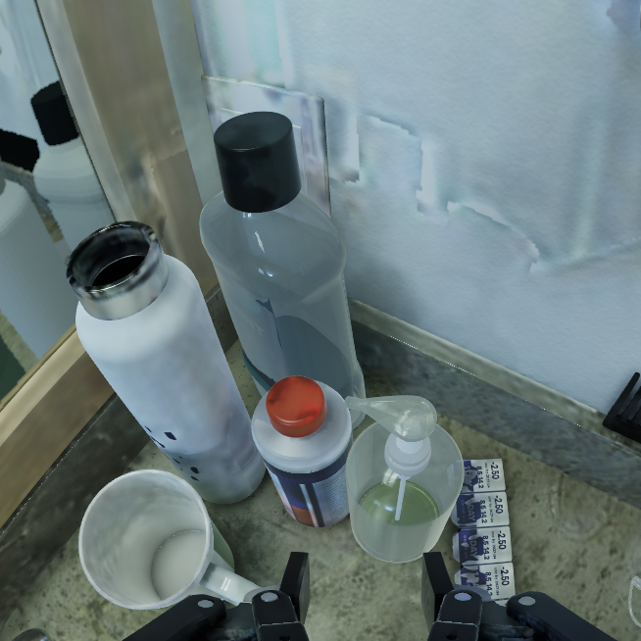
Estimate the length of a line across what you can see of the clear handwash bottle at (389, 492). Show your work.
True size ~ 6.6 cm
Endpoints: (347, 490), (458, 496)
Size in the image = sqrt((458 - 347)**2 + (496 - 490)**2) = 111 px
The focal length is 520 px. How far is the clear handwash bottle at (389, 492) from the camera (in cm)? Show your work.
Depth = focal length * true size / size in the image = 520 * 6.6 / 111 = 30.9 cm
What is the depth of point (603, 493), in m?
0.405
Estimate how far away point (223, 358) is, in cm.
30.8
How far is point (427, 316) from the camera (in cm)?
40.5
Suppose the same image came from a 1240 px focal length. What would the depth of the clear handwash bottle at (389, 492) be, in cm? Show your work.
Depth = focal length * true size / size in the image = 1240 * 6.6 / 111 = 73.7 cm
